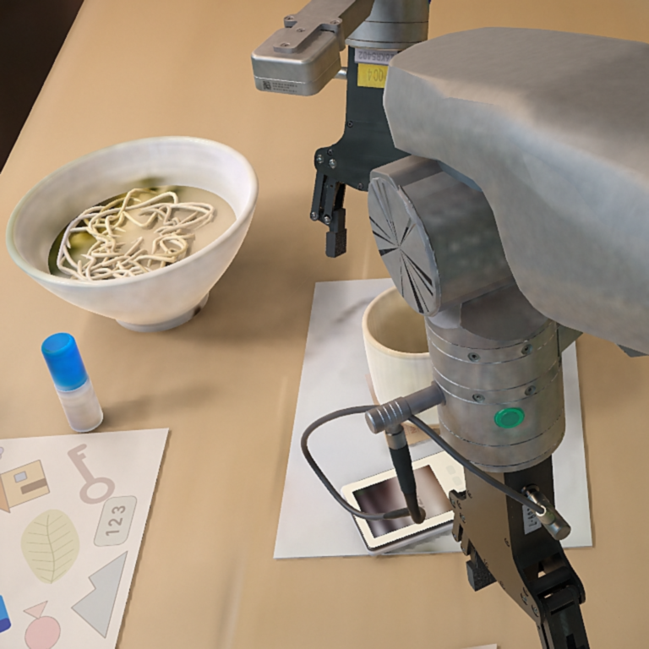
(1) The small blue capped cylinder at pixel (84, 413) is how far from the camera (inches)? A rough figure will do. Number only.
Solution: 38
(2) Camera distance of the white bowl at pixel (119, 215) (inches)? A rough figure will do. Number only.
Solution: 43
(3) Estimate the real-world distance between the small blue capped cylinder at pixel (84, 413) and the point at (622, 160). I need it in inches. A rough figure will do. Number only.
Solution: 26
(4) Identify whichever of the point at (446, 225) and the point at (622, 160) lies farther from the camera.
Solution: point at (446, 225)
(5) What's the range from the camera to the point at (239, 189) (inches)? A rough figure will do. Number only.
Solution: 42
(6) How far does the point at (111, 492) lie from the point of view of this shot (inches)? A rough figure will do. Number only.
Solution: 37
(7) Tell me if the point at (231, 193) is nearer to the camera than 90 in.
Solution: Yes.
